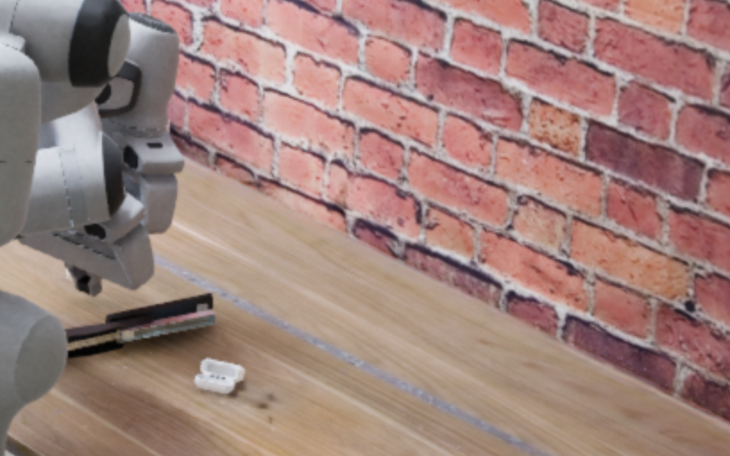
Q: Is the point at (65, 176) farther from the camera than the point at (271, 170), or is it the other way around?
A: The point at (271, 170).
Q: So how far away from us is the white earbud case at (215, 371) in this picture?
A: ~3.70 meters.
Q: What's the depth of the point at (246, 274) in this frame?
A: ~3.99 meters.
